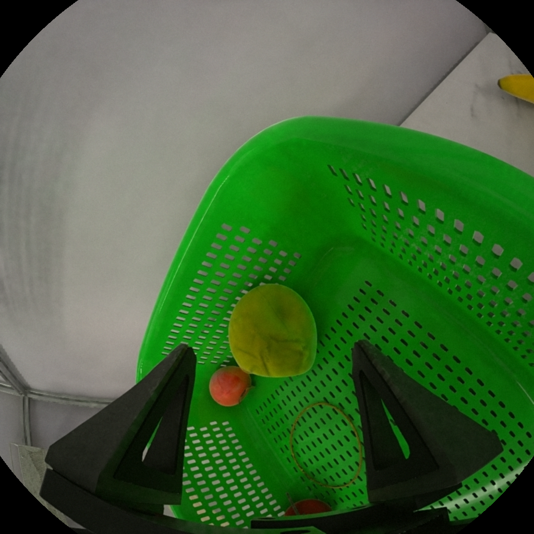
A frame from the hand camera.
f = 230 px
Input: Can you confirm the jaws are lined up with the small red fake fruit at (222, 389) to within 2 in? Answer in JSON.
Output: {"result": false}
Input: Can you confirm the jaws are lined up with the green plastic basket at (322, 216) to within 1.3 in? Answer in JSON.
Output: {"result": false}
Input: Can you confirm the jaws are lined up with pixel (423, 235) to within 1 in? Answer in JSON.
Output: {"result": false}
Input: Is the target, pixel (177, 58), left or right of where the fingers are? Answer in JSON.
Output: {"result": "left"}
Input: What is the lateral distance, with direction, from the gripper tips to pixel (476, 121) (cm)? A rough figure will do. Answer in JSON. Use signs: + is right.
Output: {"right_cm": 16}
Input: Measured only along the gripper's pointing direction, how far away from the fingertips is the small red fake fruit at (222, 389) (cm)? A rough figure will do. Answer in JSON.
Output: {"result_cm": 3}
